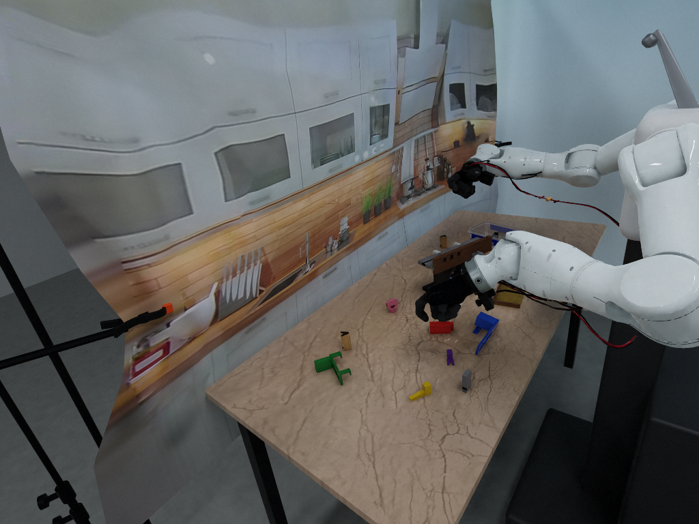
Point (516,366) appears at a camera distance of one hundred one centimetres.
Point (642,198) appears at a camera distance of sixty-seven centimetres.
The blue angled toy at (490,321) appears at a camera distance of one hundred fourteen centimetres.
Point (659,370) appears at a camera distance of one hundred two centimetres.
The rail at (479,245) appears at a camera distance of one hundred thirty centimetres.
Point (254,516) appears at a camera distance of one hundred fifty-one centimetres.
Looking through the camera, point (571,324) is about one hundred ninety-two centimetres away.
